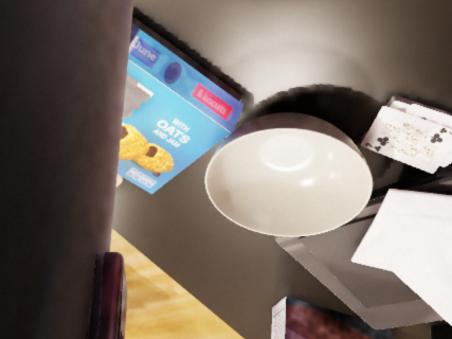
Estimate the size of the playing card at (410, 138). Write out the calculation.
Real size ≈ 8.5 cm
Edge pixels: (371, 124), (447, 153)
Size in the image = sqrt((447 - 371)^2 + (153 - 124)^2) = 81 px
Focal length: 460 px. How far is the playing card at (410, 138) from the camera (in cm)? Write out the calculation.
Distance = focal length * real size / size in the image = 460 * 8.5 / 81 = 48.3 cm
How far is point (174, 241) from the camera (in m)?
0.694
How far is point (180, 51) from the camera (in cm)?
44.7
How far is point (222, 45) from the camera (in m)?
0.437
